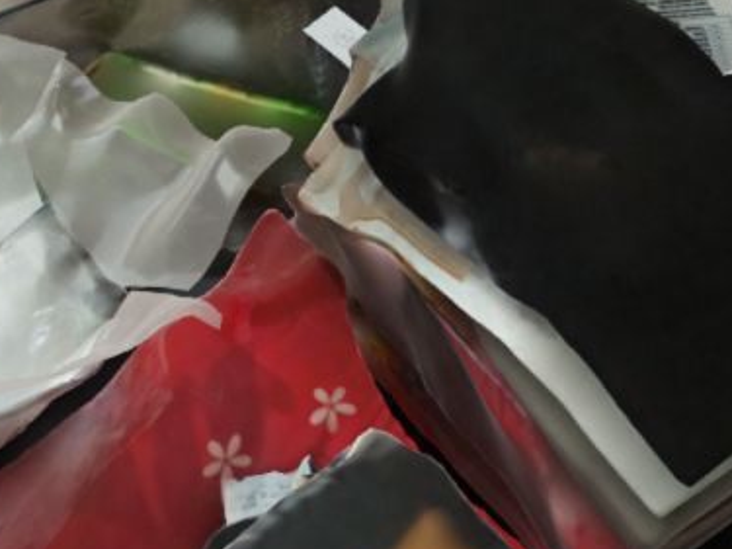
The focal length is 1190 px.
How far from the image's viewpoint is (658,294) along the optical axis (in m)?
0.594

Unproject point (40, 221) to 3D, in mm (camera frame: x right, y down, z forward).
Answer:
(-238, -39, 852)

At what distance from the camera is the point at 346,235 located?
2.332ft

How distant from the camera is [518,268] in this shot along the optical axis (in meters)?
0.632

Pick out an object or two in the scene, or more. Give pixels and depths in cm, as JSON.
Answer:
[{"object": "translucent plastic bag", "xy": [90, 172], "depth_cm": 81.8}]

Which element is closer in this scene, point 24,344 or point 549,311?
point 549,311

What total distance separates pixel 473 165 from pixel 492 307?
82 millimetres

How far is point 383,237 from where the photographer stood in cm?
69.0

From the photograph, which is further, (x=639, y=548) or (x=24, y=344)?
(x=24, y=344)

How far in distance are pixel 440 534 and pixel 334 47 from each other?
50.3cm

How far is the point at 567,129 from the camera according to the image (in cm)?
60.5

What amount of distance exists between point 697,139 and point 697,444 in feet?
0.483

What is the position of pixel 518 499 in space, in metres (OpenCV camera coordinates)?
(0.090, 0.135, 0.729)

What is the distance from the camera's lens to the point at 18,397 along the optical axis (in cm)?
76.9

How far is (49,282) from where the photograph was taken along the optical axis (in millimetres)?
809

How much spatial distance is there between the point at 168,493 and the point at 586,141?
0.975ft

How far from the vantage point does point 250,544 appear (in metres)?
0.538
